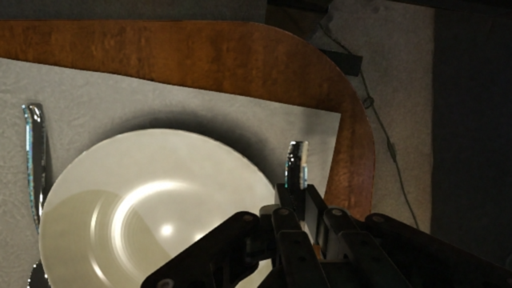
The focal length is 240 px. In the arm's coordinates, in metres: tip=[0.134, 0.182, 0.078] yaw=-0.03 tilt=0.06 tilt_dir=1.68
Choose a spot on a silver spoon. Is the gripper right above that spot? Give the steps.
Silver spoon: at (33, 158)
Where the gripper would land: (281, 169)
Gap right in the picture ≈ -0.225 m
Gap up in the picture ≈ 0.007 m
Picture right, in the arm's axes = (cos(yaw), sin(yaw)) = (cos(-0.03), sin(-0.03)) = (1.000, -0.030)
Picture up, in the arm's axes = (-sin(yaw), cos(yaw)) = (0.030, 1.000)
Move = gap right * picture right + gap up * picture up = -0.225 * (1.000, -0.030) + 0.007 * (0.030, 1.000) = (-0.225, 0.014) m
Target = tip + move = (0.134, 0.182) + (-0.225, 0.014) = (-0.091, 0.196) m
Length of the move = sqrt((-0.225)^2 + 0.014^2) = 0.225 m
Lined up (within 0.02 m)? 0.225 >= 0.02, so no
